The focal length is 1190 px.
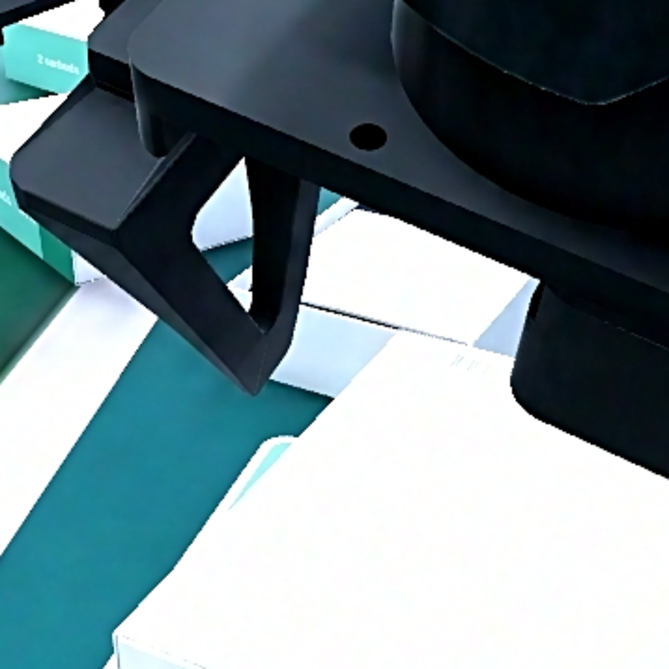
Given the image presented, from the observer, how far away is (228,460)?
385mm

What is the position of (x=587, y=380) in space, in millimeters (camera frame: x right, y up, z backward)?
(28, -5, -132)

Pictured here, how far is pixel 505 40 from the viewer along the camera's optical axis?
0.103 meters

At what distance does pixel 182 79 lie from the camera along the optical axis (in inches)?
5.28

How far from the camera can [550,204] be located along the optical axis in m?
0.124

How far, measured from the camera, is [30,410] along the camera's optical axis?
408 mm

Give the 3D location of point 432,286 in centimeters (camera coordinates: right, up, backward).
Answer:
(3.6, 1.7, -43.6)

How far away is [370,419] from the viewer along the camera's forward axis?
26.8cm

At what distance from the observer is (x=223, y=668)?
19.8cm

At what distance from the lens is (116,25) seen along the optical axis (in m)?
0.173

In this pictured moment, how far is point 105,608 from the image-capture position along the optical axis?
321mm
